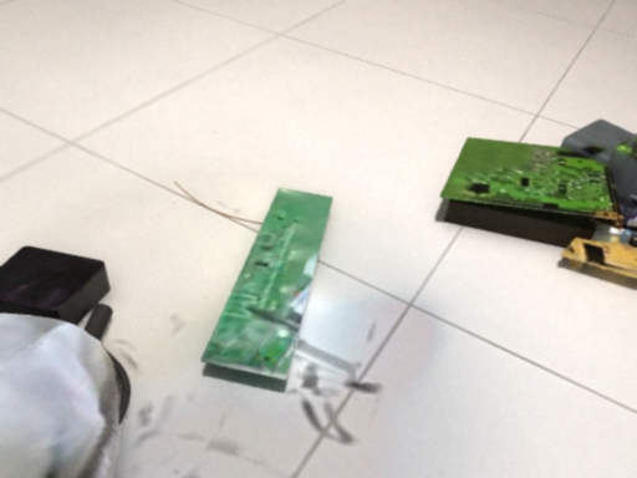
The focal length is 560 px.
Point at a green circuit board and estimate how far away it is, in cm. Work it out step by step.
Location: (289, 247)
Edges: (240, 272), (308, 290)
Apparent size = sqrt((308 - 240)^2 + (290 - 272)^2) = 70 px
Physical size: about 6.0 cm
Depth = focal length * physical size / apparent size = 560 * 6.0 / 70 = 48.0 cm
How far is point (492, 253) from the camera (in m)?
0.544
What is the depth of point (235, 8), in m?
0.990
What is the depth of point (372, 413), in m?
0.403
